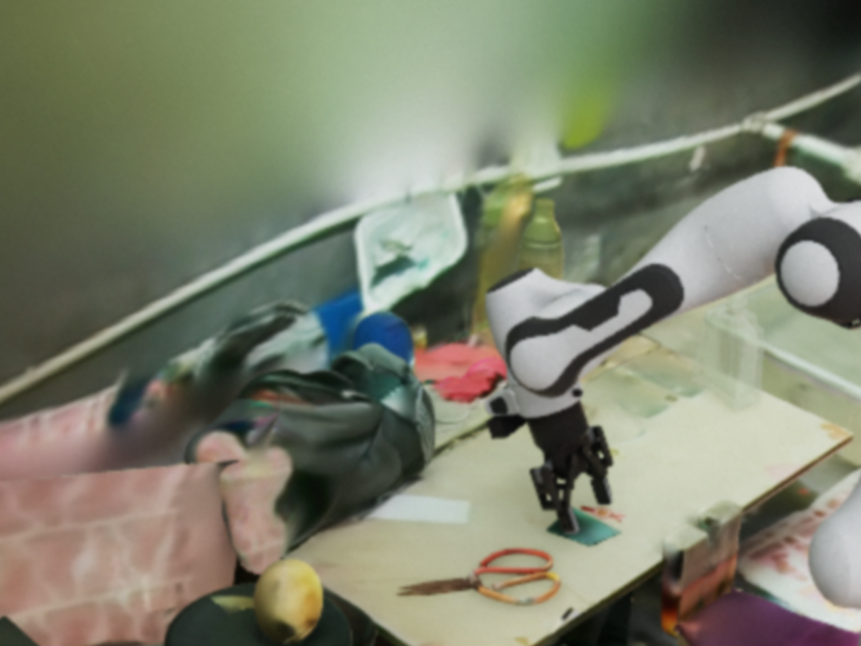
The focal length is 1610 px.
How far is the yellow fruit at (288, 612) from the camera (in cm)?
184.0
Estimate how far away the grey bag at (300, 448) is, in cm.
222.9
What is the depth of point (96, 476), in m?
2.051
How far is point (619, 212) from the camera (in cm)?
276.3
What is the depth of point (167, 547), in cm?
211.6
